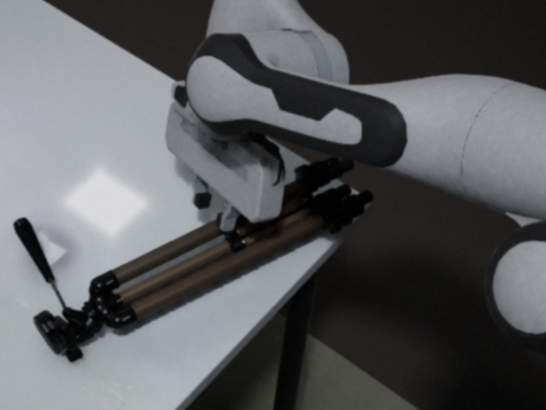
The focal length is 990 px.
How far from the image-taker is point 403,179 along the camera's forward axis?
2.289 meters

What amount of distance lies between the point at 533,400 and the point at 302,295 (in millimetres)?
755

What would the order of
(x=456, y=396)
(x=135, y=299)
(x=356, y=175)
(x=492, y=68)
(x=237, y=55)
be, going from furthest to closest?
(x=492, y=68) > (x=356, y=175) > (x=456, y=396) > (x=135, y=299) > (x=237, y=55)

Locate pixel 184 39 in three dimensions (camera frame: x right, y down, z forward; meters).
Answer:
(-0.227, -0.425, 2.537)

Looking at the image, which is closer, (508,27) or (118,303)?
(118,303)

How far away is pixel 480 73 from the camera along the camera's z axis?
2.547 meters

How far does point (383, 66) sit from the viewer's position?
2533mm

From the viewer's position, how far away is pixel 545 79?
2551 millimetres

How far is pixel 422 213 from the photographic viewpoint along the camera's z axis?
7.303ft

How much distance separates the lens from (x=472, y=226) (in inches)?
87.22

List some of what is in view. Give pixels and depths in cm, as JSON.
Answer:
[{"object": "tripod", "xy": [130, 301], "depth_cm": 118.0}]

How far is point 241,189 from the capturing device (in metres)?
1.099

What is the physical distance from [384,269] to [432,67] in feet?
2.211

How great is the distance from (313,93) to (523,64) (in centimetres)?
183.0

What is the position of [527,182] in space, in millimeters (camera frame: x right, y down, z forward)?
(201, -18, 788)

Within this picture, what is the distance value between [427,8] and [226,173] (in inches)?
67.80

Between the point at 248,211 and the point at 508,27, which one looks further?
the point at 508,27

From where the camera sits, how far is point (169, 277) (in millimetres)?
1178
